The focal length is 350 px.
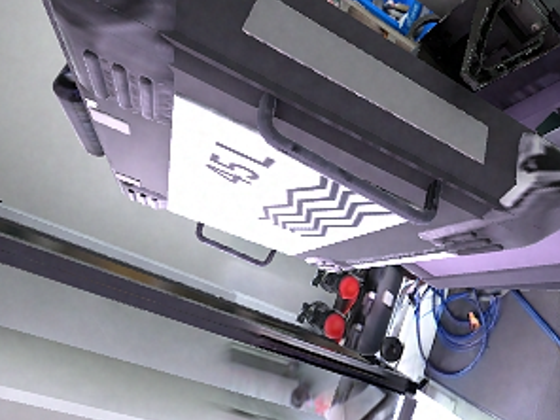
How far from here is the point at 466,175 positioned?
8.66 inches

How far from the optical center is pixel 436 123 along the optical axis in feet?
0.688

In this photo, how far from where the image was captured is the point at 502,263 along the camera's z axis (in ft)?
1.522

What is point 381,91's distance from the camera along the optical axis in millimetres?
201

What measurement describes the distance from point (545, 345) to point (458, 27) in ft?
4.873

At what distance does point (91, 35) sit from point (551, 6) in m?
0.282

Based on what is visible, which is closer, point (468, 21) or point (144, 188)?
point (468, 21)

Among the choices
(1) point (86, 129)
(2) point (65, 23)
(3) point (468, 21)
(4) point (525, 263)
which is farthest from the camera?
(4) point (525, 263)

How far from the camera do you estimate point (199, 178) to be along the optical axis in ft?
1.099

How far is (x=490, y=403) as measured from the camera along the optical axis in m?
1.374

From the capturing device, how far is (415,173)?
217mm

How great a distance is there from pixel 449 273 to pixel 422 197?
395 millimetres

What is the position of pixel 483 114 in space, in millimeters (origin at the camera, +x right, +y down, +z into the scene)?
(143, -67, 228)

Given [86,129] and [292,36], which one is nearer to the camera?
[292,36]

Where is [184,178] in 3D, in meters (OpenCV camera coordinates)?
(-0.088, -0.032, 0.349)

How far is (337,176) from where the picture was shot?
0.634 feet

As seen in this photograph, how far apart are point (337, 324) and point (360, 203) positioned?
177.5 centimetres
